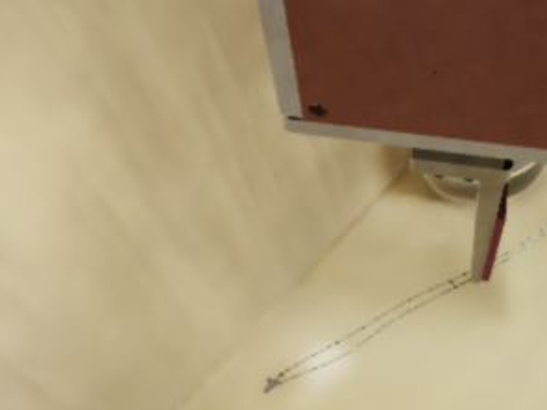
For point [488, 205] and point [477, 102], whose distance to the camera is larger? Point [488, 205].
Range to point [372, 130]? About 14.9cm.
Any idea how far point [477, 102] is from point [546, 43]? About 2.2cm.
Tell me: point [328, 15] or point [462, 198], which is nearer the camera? Point [328, 15].
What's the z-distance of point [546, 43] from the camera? About 11.3cm.
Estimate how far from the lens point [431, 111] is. About 13.8cm.
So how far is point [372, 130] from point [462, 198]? About 15.7cm.
